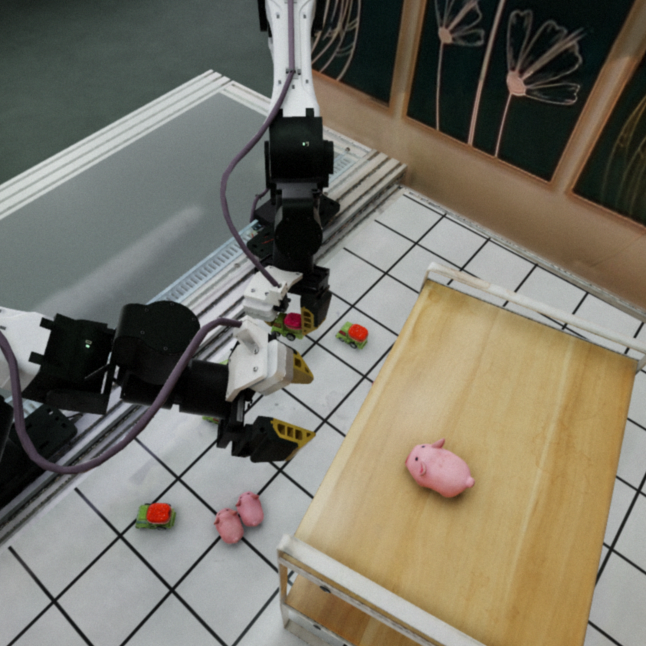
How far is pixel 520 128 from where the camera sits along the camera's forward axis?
0.953m

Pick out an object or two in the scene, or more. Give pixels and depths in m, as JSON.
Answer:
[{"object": "toy truck", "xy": [149, 512], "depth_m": 0.680}, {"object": "pink pig toy", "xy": [244, 505], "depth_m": 0.699}]

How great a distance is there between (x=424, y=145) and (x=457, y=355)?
74.6 cm

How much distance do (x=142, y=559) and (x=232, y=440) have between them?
25.7 cm

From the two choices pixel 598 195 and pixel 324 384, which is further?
pixel 598 195

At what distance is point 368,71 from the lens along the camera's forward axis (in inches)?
42.51

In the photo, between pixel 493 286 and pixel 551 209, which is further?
pixel 551 209

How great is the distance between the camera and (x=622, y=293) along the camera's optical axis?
1.033 m

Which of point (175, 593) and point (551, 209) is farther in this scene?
point (551, 209)

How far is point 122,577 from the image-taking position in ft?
2.183

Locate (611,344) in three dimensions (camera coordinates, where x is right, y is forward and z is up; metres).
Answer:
(0.478, 0.904, -0.036)

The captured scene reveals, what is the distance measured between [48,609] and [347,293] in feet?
2.052

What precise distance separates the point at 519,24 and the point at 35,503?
1006 millimetres

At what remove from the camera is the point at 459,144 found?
3.454 feet

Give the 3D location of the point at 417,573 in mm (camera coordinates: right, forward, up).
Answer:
(65, 371, -172)

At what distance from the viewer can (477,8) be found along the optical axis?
871 mm

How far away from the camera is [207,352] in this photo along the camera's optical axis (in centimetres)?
89.0

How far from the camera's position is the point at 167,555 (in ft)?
2.238
